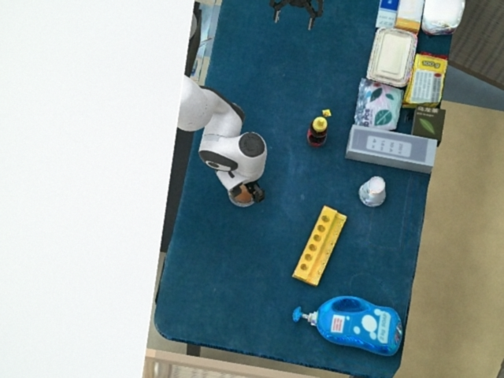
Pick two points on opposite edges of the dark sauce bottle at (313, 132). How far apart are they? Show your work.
True span ≈ 5.6 cm
Opposite edges: (307, 131), (326, 136)
Span in the image = √((326 − 307)² + (136 − 131)²) = 20 px
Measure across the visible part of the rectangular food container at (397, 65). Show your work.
True span ≈ 12.7 cm
Opposite edges: (370, 52), (413, 61)
Span in the image = √((413 − 370)² + (61 − 52)²) = 44 px
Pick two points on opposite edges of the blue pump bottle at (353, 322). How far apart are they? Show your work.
True span ≈ 30.3 cm
Opposite edges: (296, 308), (402, 334)
Span in the image = √((402 − 296)² + (334 − 308)²) = 109 px
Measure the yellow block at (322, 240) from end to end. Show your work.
True span ≈ 22.8 cm
Opposite edges: (304, 281), (336, 211)
Span in the image = √((336 − 304)² + (281 − 211)²) = 77 px
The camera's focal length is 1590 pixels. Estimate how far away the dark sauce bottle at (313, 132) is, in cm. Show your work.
Depth = focal length × true span / span in the image = 1590 × 5.6 / 20 = 445.2 cm
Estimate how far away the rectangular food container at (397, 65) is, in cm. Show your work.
Depth = focal length × true span / span in the image = 1590 × 12.7 / 44 = 458.9 cm
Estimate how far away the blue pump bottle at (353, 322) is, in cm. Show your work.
Depth = focal length × true span / span in the image = 1590 × 30.3 / 109 = 442.0 cm
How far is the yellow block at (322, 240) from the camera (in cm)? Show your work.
Depth = focal length × true span / span in the image = 1590 × 22.8 / 77 = 470.8 cm
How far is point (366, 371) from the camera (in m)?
4.41
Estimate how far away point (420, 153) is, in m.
4.56
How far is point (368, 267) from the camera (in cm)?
450.9
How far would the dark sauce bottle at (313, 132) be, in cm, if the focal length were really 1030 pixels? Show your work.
Depth = focal length × true span / span in the image = 1030 × 5.6 / 20 = 288.4 cm
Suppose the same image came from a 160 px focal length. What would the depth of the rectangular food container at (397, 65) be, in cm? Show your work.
Depth = focal length × true span / span in the image = 160 × 12.7 / 44 = 46.2 cm
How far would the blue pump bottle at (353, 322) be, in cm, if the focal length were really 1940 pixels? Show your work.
Depth = focal length × true span / span in the image = 1940 × 30.3 / 109 = 539.3 cm
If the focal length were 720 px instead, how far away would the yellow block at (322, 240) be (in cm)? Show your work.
Depth = focal length × true span / span in the image = 720 × 22.8 / 77 = 213.2 cm
